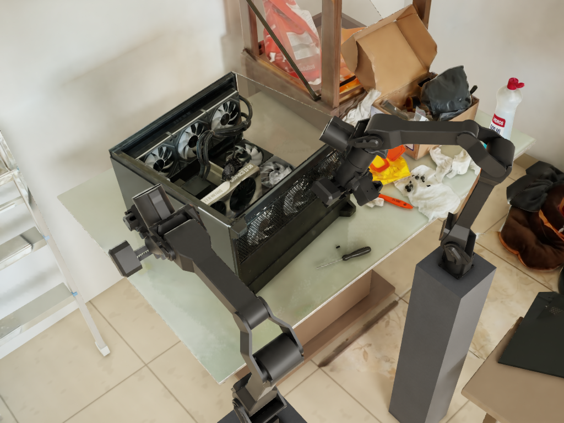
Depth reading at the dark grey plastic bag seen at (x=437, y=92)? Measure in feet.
about 5.9 ft
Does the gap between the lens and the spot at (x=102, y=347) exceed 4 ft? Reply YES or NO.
YES
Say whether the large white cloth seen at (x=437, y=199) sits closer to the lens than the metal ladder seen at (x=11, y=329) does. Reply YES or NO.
YES
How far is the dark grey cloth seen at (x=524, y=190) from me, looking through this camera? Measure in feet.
about 8.6 ft
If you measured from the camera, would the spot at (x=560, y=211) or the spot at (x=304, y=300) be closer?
the spot at (x=304, y=300)
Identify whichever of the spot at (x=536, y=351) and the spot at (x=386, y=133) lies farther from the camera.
the spot at (x=536, y=351)
